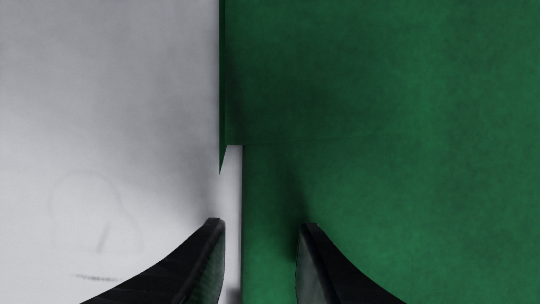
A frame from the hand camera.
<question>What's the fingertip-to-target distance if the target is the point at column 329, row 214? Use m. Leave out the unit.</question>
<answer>0.028</answer>
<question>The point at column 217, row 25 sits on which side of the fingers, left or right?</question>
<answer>left</answer>
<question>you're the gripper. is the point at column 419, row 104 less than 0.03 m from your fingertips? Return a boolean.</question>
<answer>false</answer>
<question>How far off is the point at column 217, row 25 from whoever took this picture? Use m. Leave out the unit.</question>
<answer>0.127</answer>
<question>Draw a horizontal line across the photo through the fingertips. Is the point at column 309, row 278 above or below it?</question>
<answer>below</answer>
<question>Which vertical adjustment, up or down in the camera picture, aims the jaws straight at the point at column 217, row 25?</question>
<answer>up</answer>
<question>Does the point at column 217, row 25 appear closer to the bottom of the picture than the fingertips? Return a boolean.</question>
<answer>false</answer>
